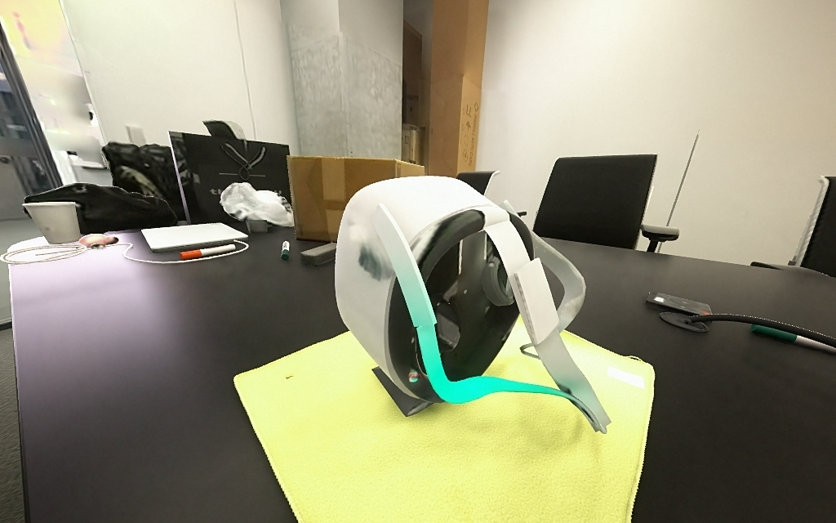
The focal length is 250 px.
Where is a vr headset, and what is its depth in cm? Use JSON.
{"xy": [400, 265], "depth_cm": 16.3}
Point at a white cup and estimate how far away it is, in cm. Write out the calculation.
Position in the image: (55, 227)
Edge pixels: (50, 201), (52, 243)
Apparent size = √((52 - 50)² + (243 - 201)²) = 42 px
True size ≈ 12.5 cm
Distance = focal length · true size / apparent size = 250 · 12.5 / 42 = 74.4 cm
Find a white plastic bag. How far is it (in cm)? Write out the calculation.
Position in the image: (272, 211)
Edge pixels: (250, 232), (264, 190)
Apparent size = √((264 - 250)² + (232 - 190)²) = 44 px
True size ≈ 16.6 cm
Distance = focal length · true size / apparent size = 250 · 16.6 / 44 = 94.3 cm
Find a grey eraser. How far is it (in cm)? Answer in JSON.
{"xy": [329, 255], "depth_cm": 65.6}
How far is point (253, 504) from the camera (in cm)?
17.4
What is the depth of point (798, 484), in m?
0.20
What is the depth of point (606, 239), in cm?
120.7
